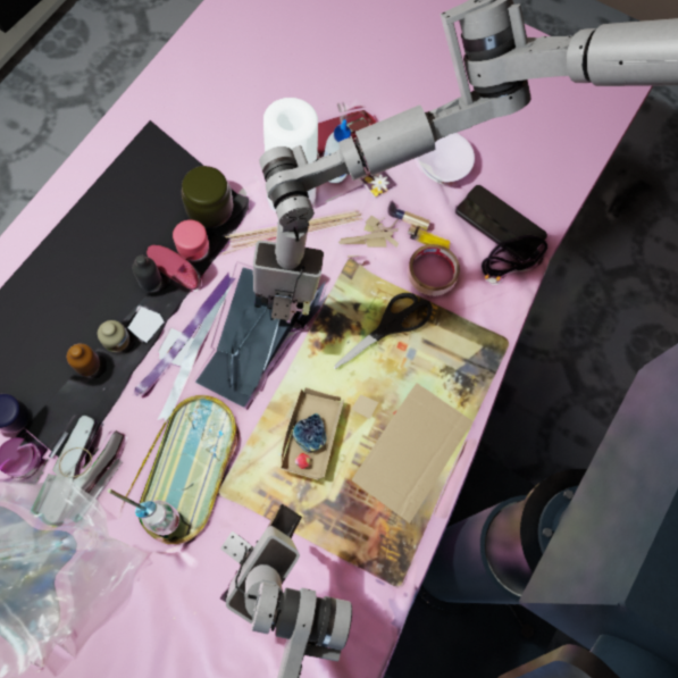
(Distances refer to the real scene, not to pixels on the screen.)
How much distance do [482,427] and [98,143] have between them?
35.19 inches

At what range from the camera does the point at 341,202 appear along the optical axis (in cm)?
132.3

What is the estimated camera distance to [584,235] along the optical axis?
2.145 meters

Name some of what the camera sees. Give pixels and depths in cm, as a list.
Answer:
- brown cardboard box (309, 406): 117.0 cm
- yellow printed sheet (356, 524): 111.1 cm
- striped oval tray (190, 492): 111.1 cm
- clear plastic bag (19, 542): 104.9 cm
- navy cylinder (6, 410): 109.2 cm

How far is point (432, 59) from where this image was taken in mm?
1457

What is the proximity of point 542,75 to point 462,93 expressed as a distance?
0.098 m

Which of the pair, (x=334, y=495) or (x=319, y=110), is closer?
(x=334, y=495)

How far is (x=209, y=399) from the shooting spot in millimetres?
1162

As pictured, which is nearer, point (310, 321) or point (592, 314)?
point (310, 321)

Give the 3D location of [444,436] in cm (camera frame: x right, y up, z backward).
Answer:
(17.9, -16.6, -117.0)

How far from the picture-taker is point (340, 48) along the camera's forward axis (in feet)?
4.767

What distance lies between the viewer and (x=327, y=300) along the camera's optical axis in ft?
4.093

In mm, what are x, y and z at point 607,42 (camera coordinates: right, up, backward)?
(266, 294, -698)

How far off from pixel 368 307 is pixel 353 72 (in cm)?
52.3

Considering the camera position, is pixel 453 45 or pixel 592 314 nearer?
pixel 453 45

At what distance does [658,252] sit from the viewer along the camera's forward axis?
84.24 inches

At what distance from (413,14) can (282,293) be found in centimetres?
81.0

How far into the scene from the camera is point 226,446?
1.141 m
